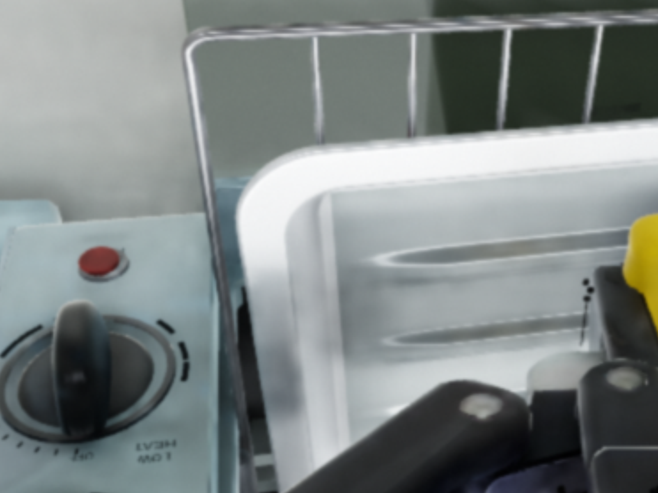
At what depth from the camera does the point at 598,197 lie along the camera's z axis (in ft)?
0.703

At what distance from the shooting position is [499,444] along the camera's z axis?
0.377 ft

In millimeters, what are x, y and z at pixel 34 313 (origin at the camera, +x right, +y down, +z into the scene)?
(-70, 16, 264)

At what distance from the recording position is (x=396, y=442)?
11.5 cm

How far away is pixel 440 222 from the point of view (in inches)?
8.49

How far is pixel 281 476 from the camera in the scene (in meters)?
0.249

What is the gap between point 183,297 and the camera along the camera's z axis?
0.874 ft

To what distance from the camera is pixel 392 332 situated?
236 millimetres

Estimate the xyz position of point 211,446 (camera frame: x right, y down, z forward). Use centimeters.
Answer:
(-2.4, 4.3, 23.0)

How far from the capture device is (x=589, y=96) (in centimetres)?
19.8

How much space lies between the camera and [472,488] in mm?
119

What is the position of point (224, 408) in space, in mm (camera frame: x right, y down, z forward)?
(-24, 38, 250)
